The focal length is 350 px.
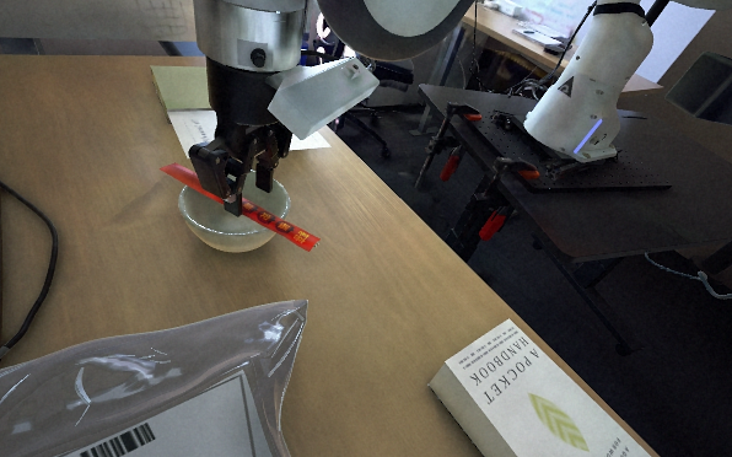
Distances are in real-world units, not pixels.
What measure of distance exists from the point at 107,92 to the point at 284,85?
569 mm

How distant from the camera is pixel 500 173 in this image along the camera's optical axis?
63.9cm

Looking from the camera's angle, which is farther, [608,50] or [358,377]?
[608,50]

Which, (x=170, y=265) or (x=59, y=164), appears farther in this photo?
(x=59, y=164)

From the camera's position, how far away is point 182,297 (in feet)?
1.329

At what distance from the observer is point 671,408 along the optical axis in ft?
4.693

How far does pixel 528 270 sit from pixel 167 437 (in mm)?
1889

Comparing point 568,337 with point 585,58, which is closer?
point 585,58

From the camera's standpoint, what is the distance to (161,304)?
39.4cm

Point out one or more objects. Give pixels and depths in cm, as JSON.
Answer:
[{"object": "black cable", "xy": [55, 236], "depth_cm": 41.3}, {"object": "white book", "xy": [490, 394], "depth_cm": 34.9}]

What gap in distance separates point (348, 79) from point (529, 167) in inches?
18.06

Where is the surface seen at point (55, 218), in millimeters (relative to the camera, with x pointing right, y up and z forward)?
(-378, 13, 439)

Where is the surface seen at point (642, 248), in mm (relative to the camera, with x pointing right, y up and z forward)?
(489, -35, 599)

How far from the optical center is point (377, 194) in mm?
630

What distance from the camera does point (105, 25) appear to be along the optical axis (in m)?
0.811

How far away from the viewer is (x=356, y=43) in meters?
0.224

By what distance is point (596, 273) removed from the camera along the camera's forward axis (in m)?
1.374

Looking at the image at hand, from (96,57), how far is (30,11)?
0.163 metres
